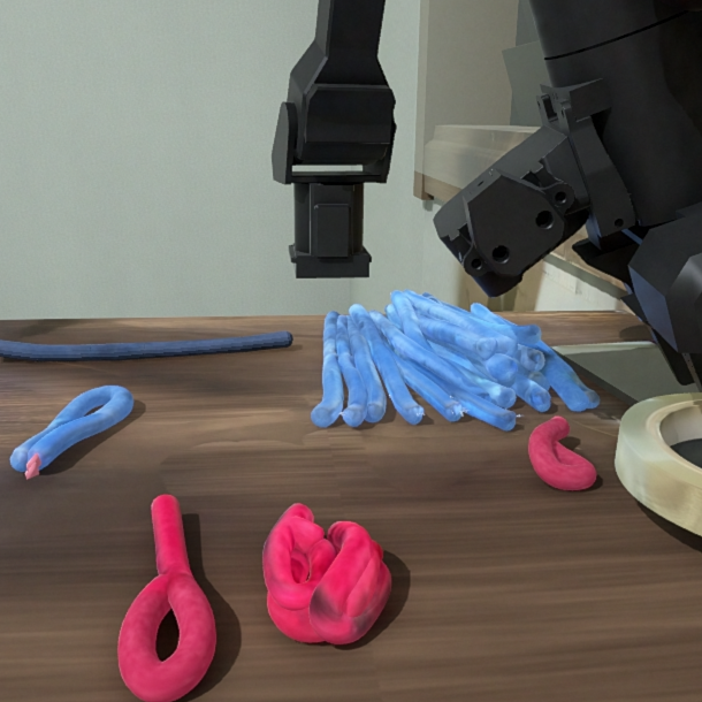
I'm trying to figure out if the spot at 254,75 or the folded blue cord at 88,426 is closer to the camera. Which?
Between the spot at 254,75 and the folded blue cord at 88,426, the one closer to the camera is the folded blue cord at 88,426.
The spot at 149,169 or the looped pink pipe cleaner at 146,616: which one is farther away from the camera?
Comparing how far the spot at 149,169 and the looped pink pipe cleaner at 146,616 are from the camera, the farther is the spot at 149,169.
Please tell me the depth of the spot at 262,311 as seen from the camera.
The camera sees the spot at 262,311 at a depth of 2.18 meters.
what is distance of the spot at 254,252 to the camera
The z-distance from the camera to the spot at 254,252 is 2.13 meters.
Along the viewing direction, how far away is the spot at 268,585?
Looking through the camera, the spot at 268,585 is about 0.19 meters away.
